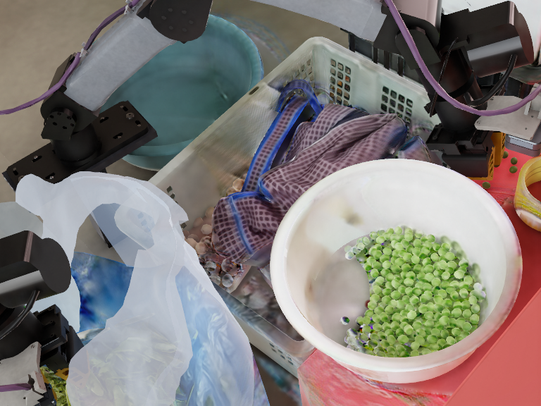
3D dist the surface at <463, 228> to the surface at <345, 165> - 21.2 cm.
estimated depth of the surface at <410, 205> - 106.2 cm.
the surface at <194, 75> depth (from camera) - 161.6 cm.
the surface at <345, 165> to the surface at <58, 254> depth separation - 30.3 cm.
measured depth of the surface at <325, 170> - 119.2 cm.
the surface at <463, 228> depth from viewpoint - 103.8 cm.
